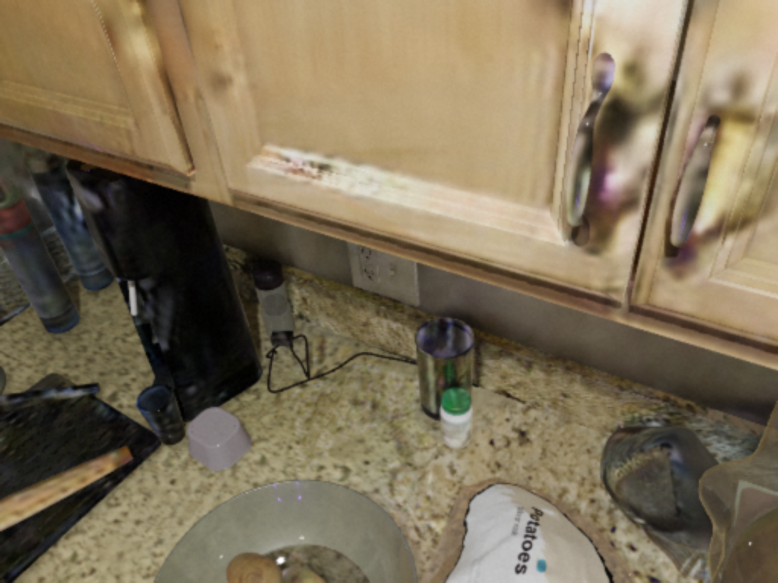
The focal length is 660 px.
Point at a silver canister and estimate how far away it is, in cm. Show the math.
Location: (450, 340)
Edges: (418, 369), (472, 369)
Span in pixels = 472 - 418 = 54 px
Physical span ≈ 7.8 cm
Depth = focal length · physical span / span in pixels = 660 · 7.8 / 54 = 95.3 cm
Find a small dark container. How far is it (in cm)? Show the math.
Location: (161, 418)
Edges: (150, 385), (170, 444)
Span in pixels = √((170 - 150)² + (444 - 385)²) = 62 px
Physical span ≈ 9.6 cm
Depth = focal length · physical span / span in pixels = 660 · 9.6 / 62 = 102.2 cm
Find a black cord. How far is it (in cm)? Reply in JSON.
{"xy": [283, 339], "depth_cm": 113.8}
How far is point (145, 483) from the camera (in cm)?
95.4
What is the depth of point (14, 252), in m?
1.102
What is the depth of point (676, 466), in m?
0.790
